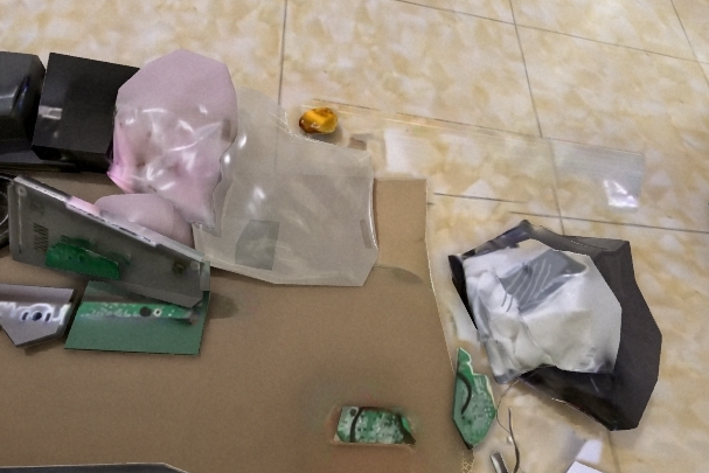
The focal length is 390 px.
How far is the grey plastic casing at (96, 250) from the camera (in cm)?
43.0
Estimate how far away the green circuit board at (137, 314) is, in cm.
47.7
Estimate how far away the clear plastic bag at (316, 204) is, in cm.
54.5
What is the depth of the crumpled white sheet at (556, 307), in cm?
52.7
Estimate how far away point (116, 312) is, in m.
0.47
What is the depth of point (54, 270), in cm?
47.3
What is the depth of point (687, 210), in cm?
74.6
